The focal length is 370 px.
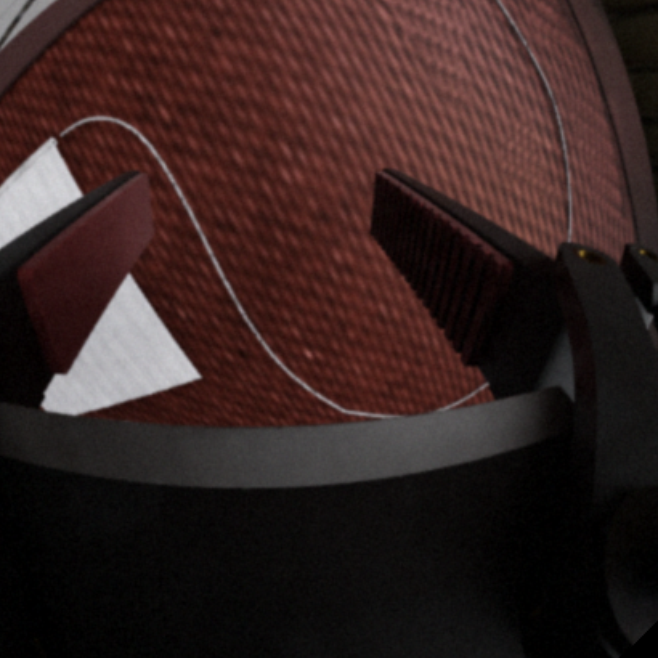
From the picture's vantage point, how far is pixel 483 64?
141 millimetres

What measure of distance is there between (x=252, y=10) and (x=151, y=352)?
0.203m

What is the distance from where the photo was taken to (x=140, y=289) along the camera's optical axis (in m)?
0.195

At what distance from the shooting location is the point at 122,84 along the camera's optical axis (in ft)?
0.437

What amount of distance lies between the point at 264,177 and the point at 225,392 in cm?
14.2

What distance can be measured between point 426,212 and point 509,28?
0.152 meters

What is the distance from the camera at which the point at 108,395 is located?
23.4cm

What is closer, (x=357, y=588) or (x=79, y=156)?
(x=357, y=588)

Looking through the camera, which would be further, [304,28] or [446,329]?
[304,28]

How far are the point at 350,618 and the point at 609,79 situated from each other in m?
0.261

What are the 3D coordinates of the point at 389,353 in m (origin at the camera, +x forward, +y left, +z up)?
(0.226, -0.037, -0.016)

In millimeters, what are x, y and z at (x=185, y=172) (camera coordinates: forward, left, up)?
(162, 71, 77)

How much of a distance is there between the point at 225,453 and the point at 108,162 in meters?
0.194

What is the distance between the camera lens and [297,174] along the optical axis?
167mm

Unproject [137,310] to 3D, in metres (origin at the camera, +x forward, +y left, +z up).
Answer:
(0.196, 0.112, 0.008)

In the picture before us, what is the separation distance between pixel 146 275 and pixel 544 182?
0.770 feet

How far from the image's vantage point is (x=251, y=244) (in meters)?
0.185

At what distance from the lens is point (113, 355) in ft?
0.702

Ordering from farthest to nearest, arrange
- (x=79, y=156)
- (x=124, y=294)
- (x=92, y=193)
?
1. (x=124, y=294)
2. (x=79, y=156)
3. (x=92, y=193)

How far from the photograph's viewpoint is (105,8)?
0.108 metres

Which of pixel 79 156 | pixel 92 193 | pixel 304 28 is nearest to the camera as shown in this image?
pixel 92 193

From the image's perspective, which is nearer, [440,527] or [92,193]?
[440,527]

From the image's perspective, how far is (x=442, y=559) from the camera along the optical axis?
0.018m
